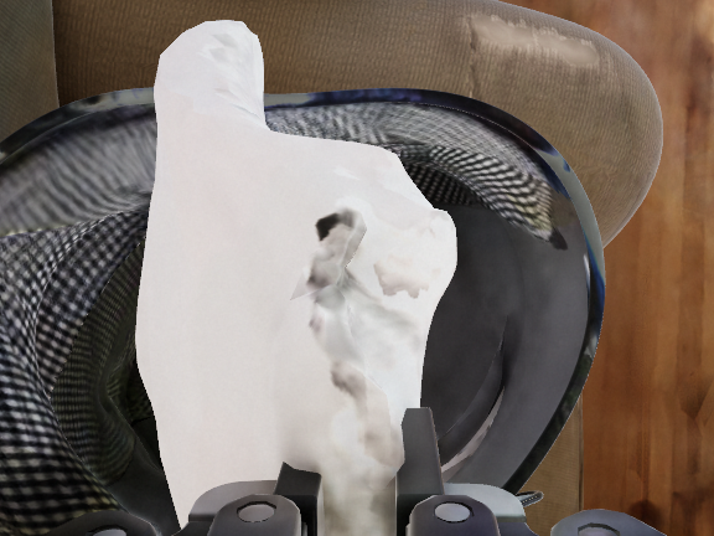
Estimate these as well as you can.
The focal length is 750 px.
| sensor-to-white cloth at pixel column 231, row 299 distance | 0.154 metres |
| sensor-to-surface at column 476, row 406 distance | 0.509 metres |
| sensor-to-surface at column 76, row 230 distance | 0.471 metres |
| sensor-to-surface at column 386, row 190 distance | 0.156 metres |
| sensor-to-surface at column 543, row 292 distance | 0.503 metres |
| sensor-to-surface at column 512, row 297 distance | 0.556 metres |
